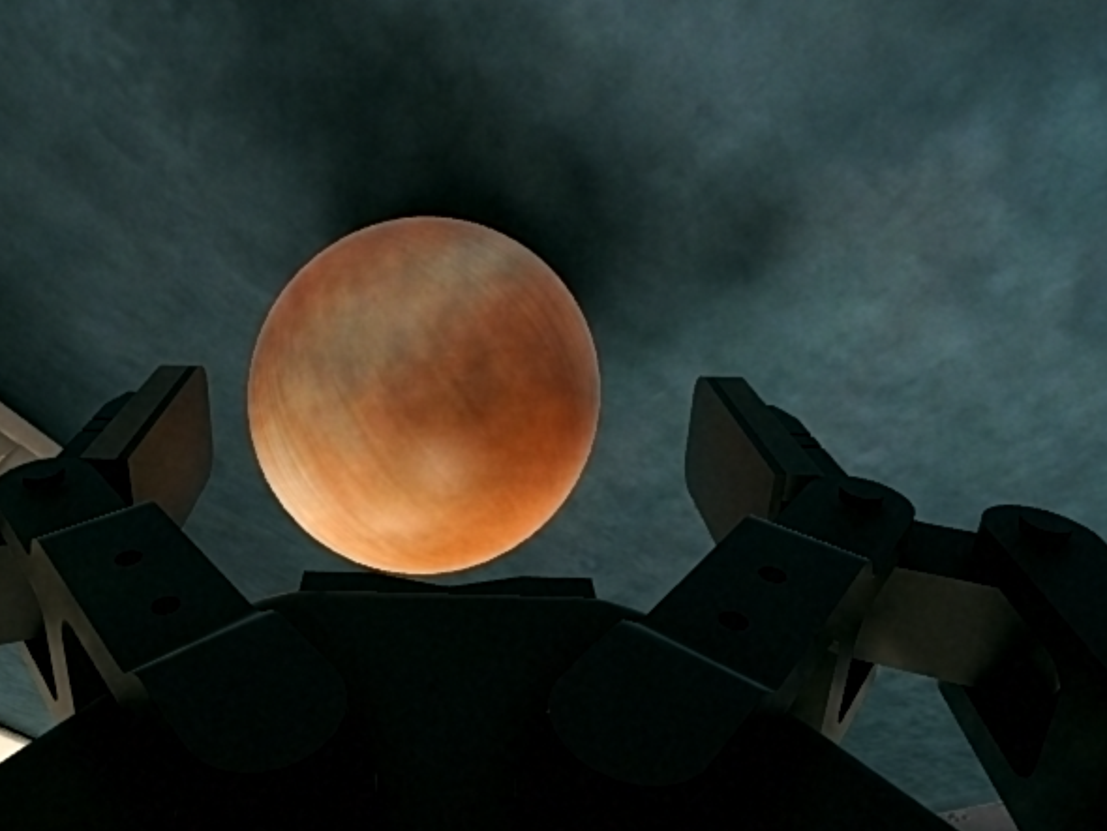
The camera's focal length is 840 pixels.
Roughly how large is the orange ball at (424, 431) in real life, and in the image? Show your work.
True size ~ 5.7 cm
Edges: (424, 218), (424, 574)
Size in the image = 574 - 218 = 356 px
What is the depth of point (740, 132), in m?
0.139
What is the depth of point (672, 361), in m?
0.174
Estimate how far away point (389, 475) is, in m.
0.122
